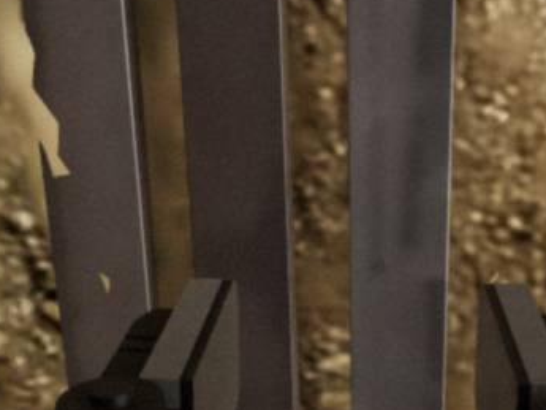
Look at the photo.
**Question:** The point at (x=70, y=276) closer than 210 mm to the lens?
**Answer:** No.

**Question:** Does the gap between the lens and the point at (x=130, y=5) exceed 470 mm?
**Answer:** No.

**Question:** depth from camera for the point at (x=171, y=391)
**Answer:** Close to 123 mm.

**Question:** I want to know how far the point at (x=91, y=38) is from the point at (x=70, y=276).
**Answer:** My estimate is 62 mm.

**Question:** I'm wondering how far the point at (x=171, y=391) is from the point at (x=288, y=280).
**Answer:** Looks like 133 mm.

**Question:** please estimate depth for the point at (x=361, y=40)
**Answer:** I'd estimate 232 mm.

**Question:** Depth of the point at (x=252, y=41) from the viewer?
**Answer:** 236 mm.

**Question:** distance from camera to the point at (x=288, y=280)?
**Answer:** Depth: 255 mm.

